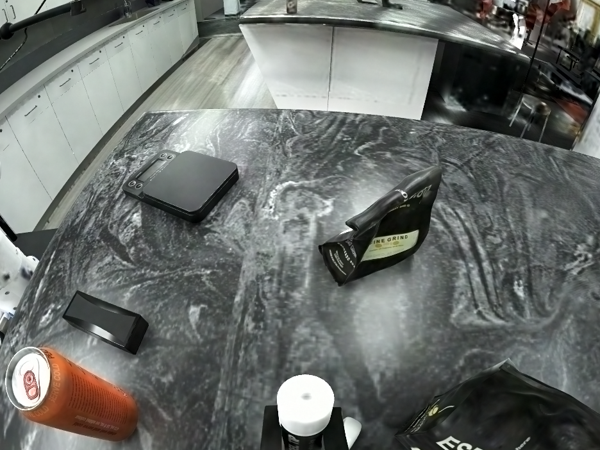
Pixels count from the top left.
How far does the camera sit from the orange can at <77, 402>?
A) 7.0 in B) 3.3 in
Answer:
A)
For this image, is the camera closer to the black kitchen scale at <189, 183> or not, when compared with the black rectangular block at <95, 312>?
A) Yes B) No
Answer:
B)
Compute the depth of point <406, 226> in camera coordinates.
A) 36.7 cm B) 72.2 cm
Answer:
A)
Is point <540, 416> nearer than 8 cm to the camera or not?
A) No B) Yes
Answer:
A)
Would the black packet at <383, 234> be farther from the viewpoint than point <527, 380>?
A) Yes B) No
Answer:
A)
